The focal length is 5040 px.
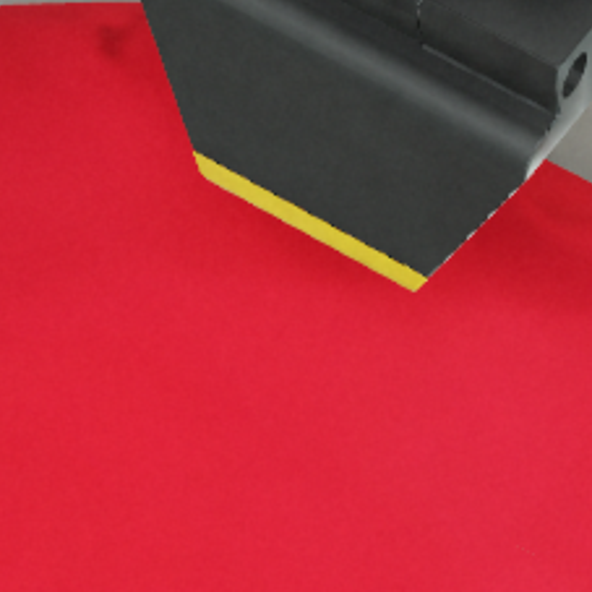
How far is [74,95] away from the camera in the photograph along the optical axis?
709 mm

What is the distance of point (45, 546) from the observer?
66.9cm

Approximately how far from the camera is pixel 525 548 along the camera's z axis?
2.183 ft

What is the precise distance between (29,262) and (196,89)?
60mm

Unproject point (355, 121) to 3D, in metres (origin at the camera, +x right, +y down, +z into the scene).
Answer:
(0.007, -0.022, 0.628)

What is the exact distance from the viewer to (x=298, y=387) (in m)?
0.681

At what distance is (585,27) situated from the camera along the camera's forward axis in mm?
612

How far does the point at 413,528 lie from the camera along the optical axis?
2.193ft

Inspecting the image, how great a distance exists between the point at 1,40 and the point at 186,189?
1.69 inches

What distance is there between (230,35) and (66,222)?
7.4 centimetres

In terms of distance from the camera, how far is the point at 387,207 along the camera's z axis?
63.7cm

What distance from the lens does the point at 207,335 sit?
2.251 ft

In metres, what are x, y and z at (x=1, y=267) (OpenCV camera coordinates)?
(-0.041, -0.004, 0.693)

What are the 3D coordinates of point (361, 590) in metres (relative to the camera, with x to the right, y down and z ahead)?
(0.009, 0.039, 0.663)

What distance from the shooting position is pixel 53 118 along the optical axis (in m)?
0.707
